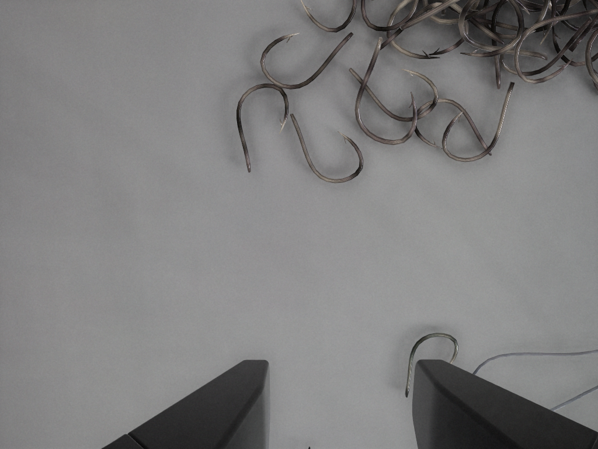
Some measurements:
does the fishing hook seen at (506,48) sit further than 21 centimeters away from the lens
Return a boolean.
False
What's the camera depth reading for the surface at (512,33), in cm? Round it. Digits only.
12
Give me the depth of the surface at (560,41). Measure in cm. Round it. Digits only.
12
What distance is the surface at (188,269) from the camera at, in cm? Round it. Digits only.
14
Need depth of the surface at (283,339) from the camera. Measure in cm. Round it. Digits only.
14
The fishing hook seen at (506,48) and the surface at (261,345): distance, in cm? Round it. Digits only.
7
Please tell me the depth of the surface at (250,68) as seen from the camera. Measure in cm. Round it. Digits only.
12
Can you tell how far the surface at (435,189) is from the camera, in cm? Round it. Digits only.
13
